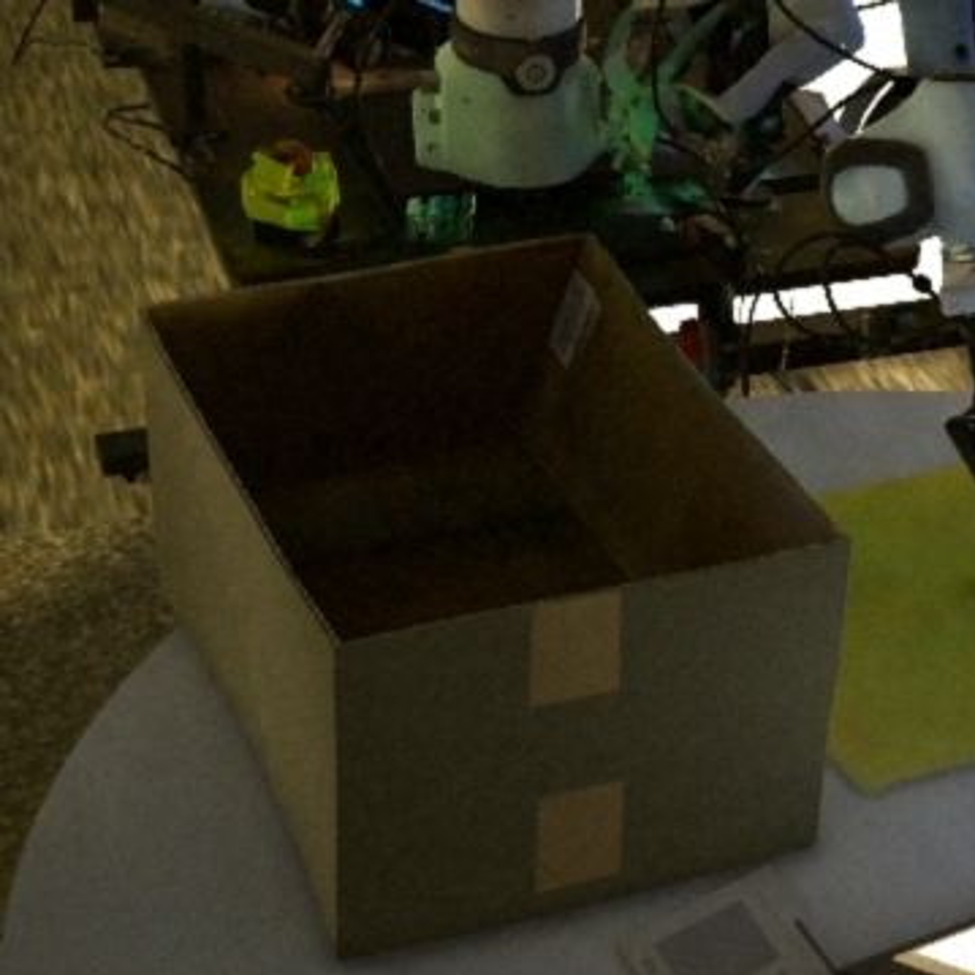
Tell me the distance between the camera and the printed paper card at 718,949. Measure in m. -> About 1.87 m
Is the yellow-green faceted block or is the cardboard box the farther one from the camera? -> The yellow-green faceted block
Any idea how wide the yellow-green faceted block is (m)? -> About 0.09 m
